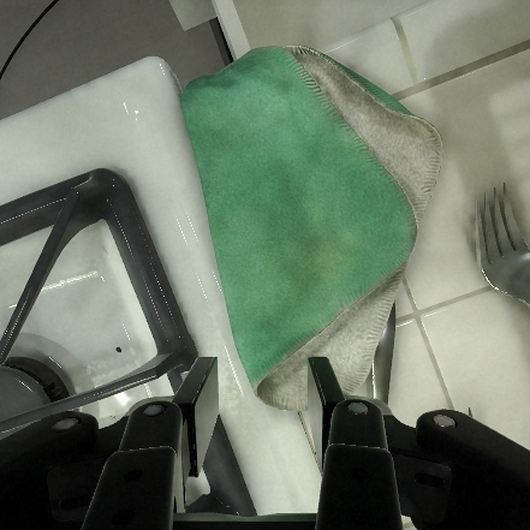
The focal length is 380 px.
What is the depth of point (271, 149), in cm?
19.7
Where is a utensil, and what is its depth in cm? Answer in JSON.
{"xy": [382, 361], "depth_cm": 20.0}
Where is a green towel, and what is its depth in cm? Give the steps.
Location: (365, 176)
Edge pixels: (294, 45), (367, 374)
Size in the image = √((367 − 294)² + (374 − 45)²) = 337 px
Actual size ≈ 17.9 cm
Depth = focal length × actual size / size in the image = 380 × 17.9 / 337 = 20.2 cm
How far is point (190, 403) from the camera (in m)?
0.099
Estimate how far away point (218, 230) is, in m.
0.198
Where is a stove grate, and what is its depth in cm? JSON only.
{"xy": [96, 186], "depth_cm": 20.2}
